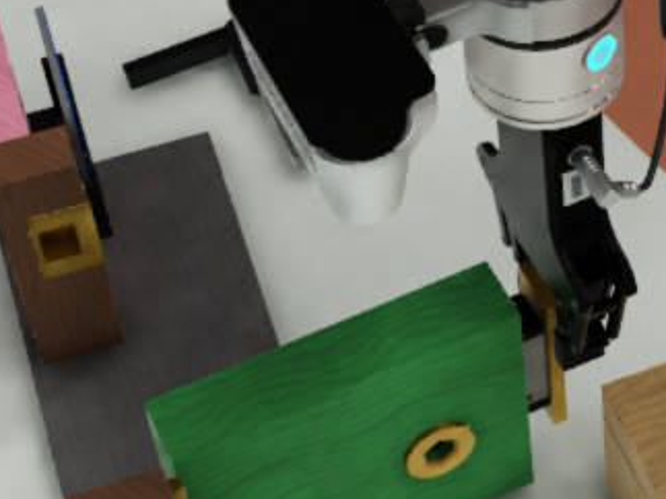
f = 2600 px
Q1. Is the plate seen at (77, 149) more distant from the camera than 60 cm?
A1. Yes

Q2. Depth of point (438, 238) minus depth of point (328, 401)? Round it.
A2. 21 cm

Q3. I'd like to know which is nearer the camera: point (372, 353) or point (293, 201).
A3. Point (372, 353)

